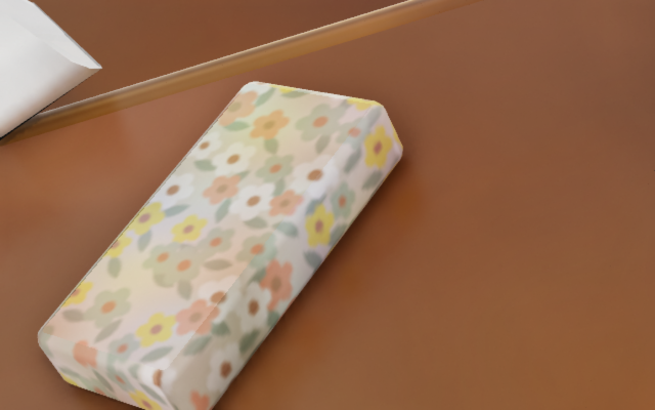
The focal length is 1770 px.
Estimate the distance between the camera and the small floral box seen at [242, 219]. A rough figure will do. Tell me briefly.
Estimated at 48 centimeters.
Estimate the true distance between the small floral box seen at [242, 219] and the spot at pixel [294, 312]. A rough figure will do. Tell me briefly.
Roughly 3 centimeters.
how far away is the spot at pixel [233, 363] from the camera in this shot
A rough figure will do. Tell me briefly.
Maybe 47 centimeters.
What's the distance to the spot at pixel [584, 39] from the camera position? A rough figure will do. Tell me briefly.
52 centimeters from the camera.
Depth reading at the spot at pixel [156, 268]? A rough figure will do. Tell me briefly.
48 centimeters from the camera.
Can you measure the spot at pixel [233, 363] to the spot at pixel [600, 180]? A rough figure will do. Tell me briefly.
11 centimeters
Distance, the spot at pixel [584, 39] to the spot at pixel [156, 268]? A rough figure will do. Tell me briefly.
~14 centimeters
